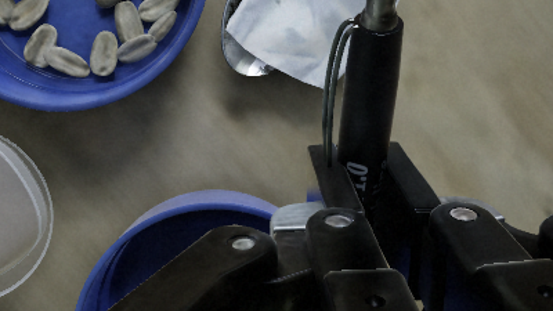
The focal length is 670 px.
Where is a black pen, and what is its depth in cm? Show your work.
Location: (371, 64)
Edges: (323, 97), (395, 108)
Size in pixels = sqrt((395 - 323)^2 + (108 - 97)^2) = 73 px
Actual size: about 1.5 cm
Distance from the camera = focal length * actual size / size in pixels = 670 * 1.5 / 73 = 13.8 cm
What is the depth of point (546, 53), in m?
0.29
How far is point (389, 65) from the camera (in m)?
0.13
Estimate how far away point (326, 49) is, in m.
0.27
